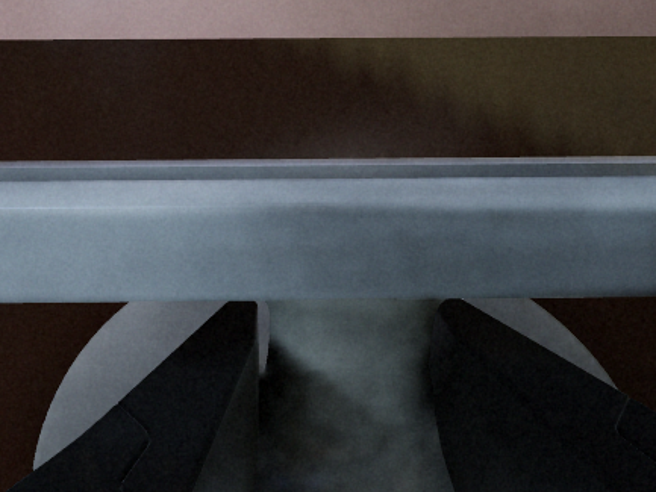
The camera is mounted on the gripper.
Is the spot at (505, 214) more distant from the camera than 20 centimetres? Nope.
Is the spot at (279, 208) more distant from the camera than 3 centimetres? Yep.
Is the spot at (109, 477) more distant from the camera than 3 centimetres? Yep.
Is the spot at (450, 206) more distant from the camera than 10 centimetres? Nope.
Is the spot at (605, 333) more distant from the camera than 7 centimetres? Yep.
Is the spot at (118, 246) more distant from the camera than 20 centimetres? Nope.
